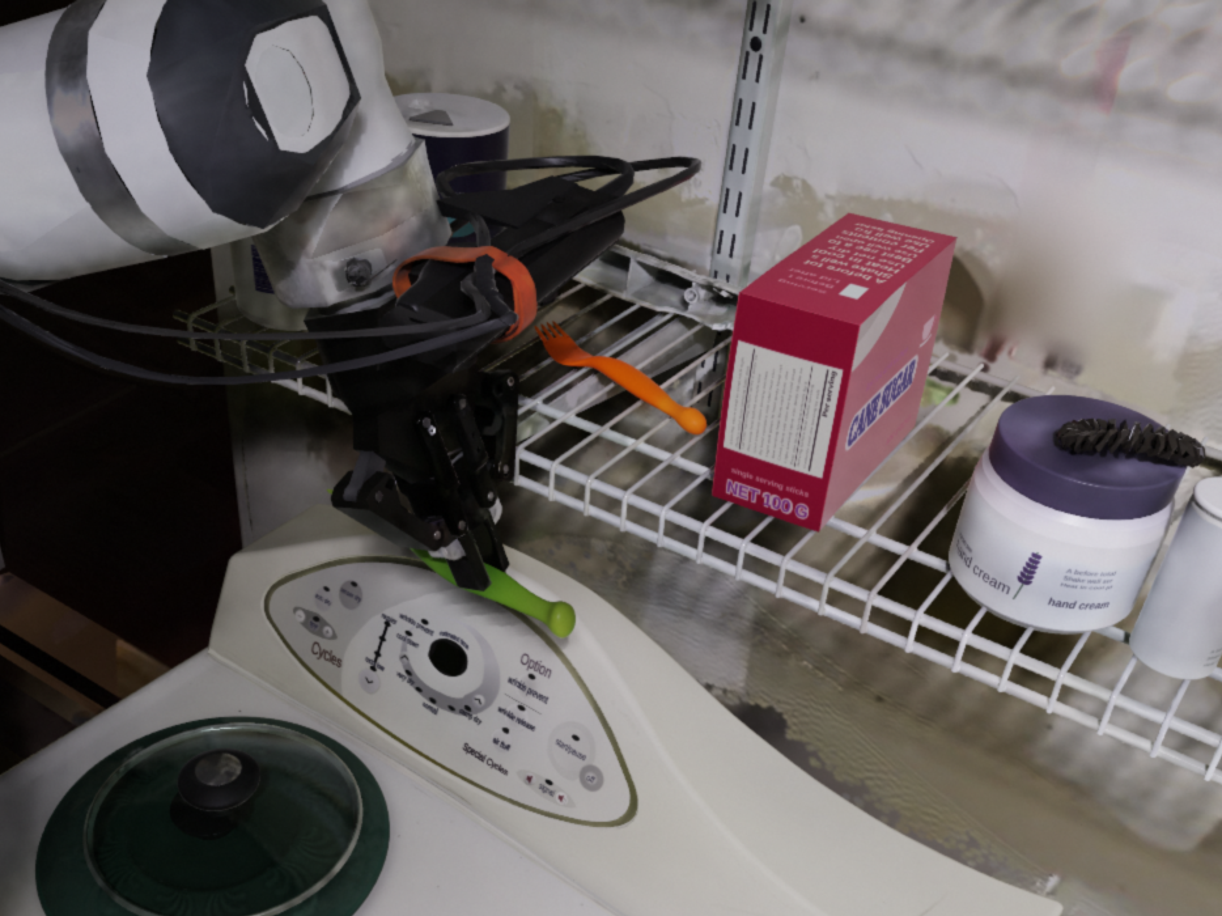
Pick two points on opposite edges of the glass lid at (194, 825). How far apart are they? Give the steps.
Real span ≈ 18.7 cm
Endpoints: (84, 825), (361, 825)
Span in pixels = 361 - 84 = 277 px
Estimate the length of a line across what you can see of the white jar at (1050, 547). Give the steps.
Real span ≈ 9.4 cm
Endpoints: (958, 522), (1148, 575)
Span in pixels = √((1148 - 958)² + (575 - 522)²) = 197 px
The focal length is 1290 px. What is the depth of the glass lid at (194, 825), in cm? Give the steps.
Distance = focal length × real span / span in pixels = 1290 × 18.7 / 277 = 87.1 cm
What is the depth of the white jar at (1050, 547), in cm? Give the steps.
Distance = focal length × real span / span in pixels = 1290 × 9.4 / 197 = 61.6 cm
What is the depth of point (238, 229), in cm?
48.5
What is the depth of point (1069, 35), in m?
0.780
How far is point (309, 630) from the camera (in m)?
1.002
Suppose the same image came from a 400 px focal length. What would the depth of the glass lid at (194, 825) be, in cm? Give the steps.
Distance = focal length × real span / span in pixels = 400 × 18.7 / 277 = 27.0 cm
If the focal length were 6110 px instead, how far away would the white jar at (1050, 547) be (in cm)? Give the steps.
Distance = focal length × real span / span in pixels = 6110 × 9.4 / 197 = 291.5 cm
